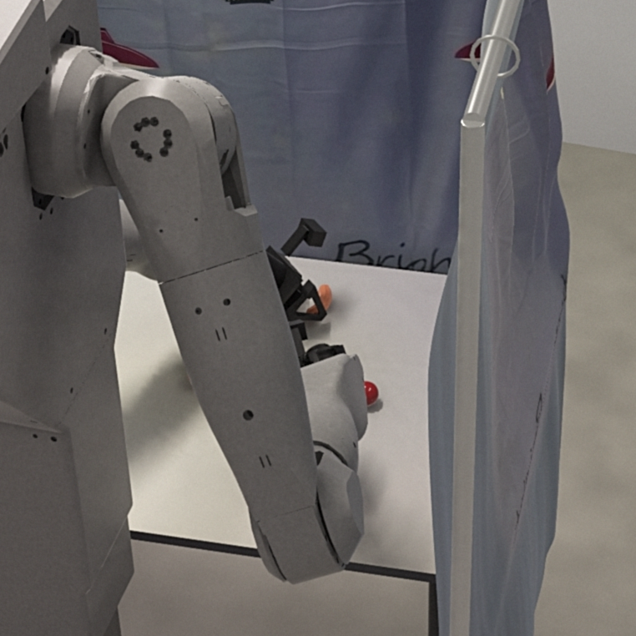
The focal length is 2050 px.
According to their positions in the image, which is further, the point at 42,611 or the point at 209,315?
the point at 42,611

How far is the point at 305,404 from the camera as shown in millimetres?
2075

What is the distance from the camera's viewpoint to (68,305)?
7.286 ft

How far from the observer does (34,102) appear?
2024 mm

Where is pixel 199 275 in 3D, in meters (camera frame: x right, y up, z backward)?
(-0.117, 0.042, -2.023)

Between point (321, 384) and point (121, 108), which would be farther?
point (321, 384)

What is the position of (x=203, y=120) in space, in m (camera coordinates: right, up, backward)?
(-0.113, 0.194, -2.011)

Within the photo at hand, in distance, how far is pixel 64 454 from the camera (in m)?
2.31

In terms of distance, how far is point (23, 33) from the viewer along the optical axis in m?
1.87

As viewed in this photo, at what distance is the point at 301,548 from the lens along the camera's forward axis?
6.834 feet

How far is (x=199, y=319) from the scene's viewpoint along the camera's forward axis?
2.03 metres

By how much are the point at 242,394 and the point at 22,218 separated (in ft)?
0.93

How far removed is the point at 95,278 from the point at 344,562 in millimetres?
442

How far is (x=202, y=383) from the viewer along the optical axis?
204.8cm

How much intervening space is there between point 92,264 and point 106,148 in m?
0.26

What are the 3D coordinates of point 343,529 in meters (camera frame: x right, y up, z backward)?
(0.026, -0.216, -2.094)

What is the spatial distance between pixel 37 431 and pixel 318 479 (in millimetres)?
373

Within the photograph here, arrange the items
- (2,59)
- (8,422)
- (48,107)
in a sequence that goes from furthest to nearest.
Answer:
(8,422)
(48,107)
(2,59)

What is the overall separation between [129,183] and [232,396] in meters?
0.23

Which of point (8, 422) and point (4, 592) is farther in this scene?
point (4, 592)

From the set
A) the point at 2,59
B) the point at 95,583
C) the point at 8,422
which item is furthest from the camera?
the point at 95,583

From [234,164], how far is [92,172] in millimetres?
146

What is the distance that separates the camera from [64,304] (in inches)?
87.03
